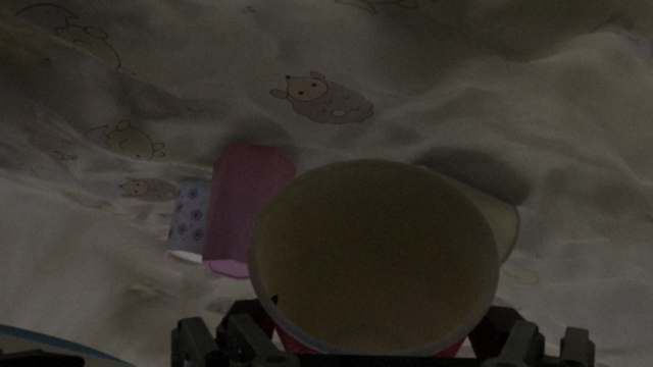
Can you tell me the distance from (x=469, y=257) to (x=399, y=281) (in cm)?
6.2

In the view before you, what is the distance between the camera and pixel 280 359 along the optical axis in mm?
117

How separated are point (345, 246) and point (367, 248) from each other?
0.037ft

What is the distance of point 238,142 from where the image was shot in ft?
1.362

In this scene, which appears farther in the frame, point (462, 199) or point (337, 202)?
point (337, 202)

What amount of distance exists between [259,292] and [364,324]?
136mm

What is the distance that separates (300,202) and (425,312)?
89mm

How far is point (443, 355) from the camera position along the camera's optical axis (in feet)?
0.552

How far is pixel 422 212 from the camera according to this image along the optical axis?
221 millimetres

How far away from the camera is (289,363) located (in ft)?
0.378

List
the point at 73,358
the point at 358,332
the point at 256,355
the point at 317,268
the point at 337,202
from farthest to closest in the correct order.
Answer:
the point at 73,358
the point at 358,332
the point at 317,268
the point at 337,202
the point at 256,355

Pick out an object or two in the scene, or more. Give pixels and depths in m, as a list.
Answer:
- red rippled paper cup (359,223): 0.238 m

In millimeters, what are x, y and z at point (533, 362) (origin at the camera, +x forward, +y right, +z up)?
(142, 57, -50)

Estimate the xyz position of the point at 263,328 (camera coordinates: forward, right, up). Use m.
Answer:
(0.177, -0.022, -0.050)

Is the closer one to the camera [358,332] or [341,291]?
[341,291]

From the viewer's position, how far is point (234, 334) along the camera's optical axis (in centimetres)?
14.3

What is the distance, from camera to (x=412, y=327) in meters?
0.269

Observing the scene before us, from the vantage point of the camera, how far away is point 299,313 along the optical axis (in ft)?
0.820
